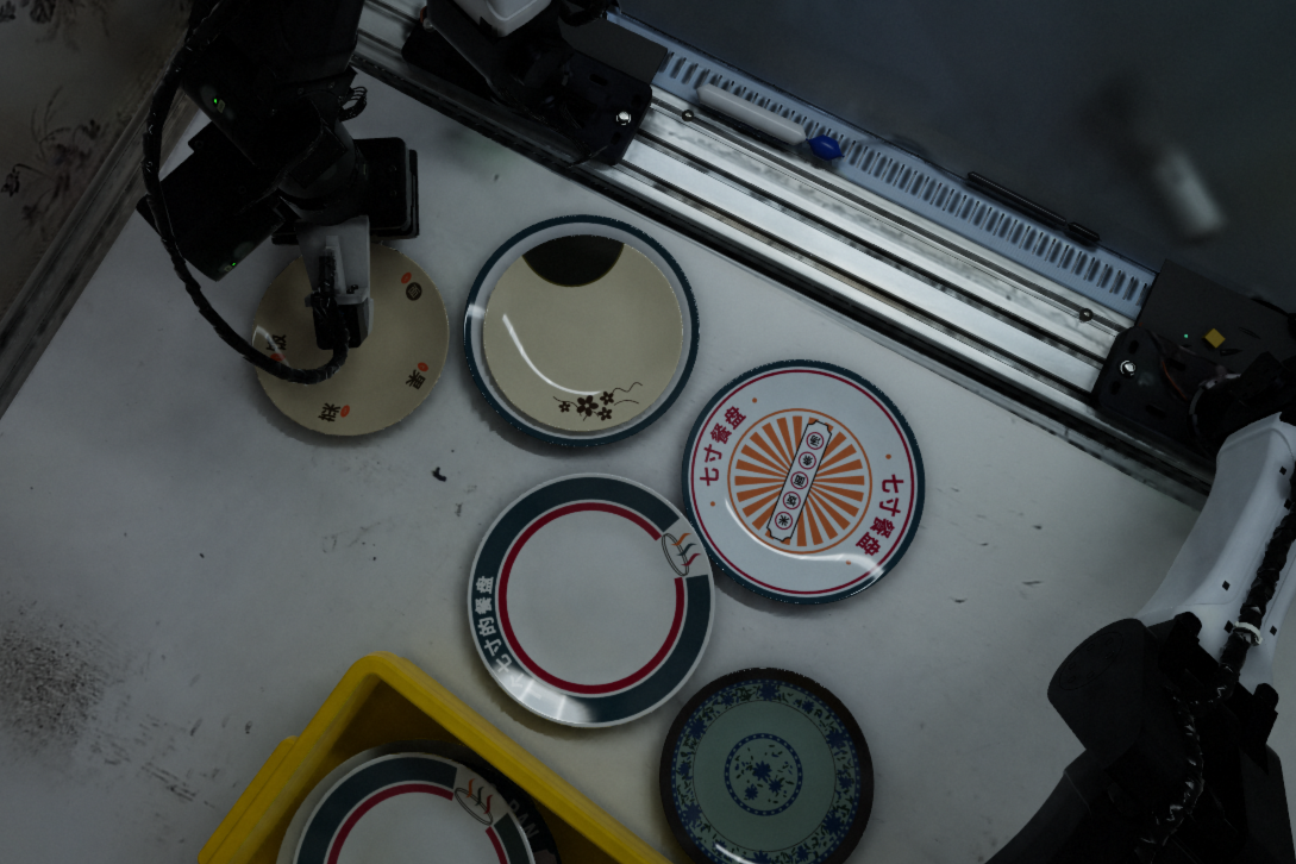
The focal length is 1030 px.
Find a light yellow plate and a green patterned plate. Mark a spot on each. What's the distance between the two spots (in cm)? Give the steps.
Light yellow plate: at (559, 306), depth ≈ 80.8 cm
Green patterned plate: at (738, 759), depth ≈ 75.2 cm
Gap across the image ≈ 35.9 cm
Depth gap = 80.8 − 75.2 = 5.6 cm
Total distance = √(gap across the image² + depth gap²) = √(35.9² + 5.6²) = 36.3 cm
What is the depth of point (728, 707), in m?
0.755
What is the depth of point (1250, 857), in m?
0.448
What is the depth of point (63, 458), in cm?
80.1
